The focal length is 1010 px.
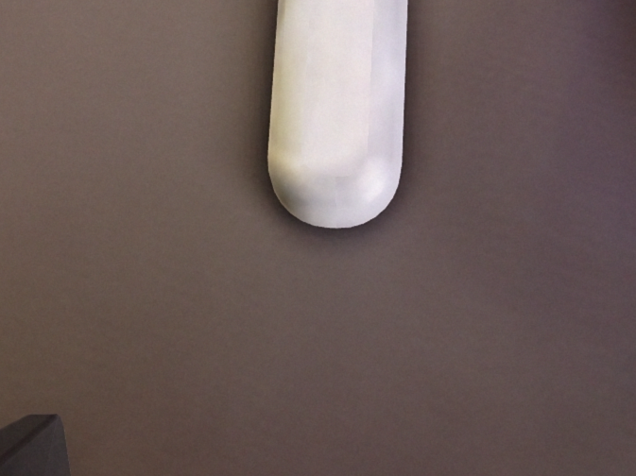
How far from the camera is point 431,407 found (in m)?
0.175

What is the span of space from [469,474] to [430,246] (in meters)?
0.040

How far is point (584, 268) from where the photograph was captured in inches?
7.05

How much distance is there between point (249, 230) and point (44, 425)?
3.92 inches

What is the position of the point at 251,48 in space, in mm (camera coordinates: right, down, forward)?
(-12, -36, 190)

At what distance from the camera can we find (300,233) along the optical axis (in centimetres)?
18.2

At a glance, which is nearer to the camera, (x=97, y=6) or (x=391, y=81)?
(x=391, y=81)

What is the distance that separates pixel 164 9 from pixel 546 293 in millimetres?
88

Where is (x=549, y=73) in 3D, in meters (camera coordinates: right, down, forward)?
(0.043, -0.031, 0.187)

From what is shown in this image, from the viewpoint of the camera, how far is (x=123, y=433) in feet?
0.575

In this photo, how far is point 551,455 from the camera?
0.566ft

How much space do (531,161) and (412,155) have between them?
0.072ft

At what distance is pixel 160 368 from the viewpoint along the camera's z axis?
177mm

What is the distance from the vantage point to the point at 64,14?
192 mm

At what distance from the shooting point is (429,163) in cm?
18.4

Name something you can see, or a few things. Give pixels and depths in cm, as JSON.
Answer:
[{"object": "white small case", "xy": [352, 72], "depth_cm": 17.0}]
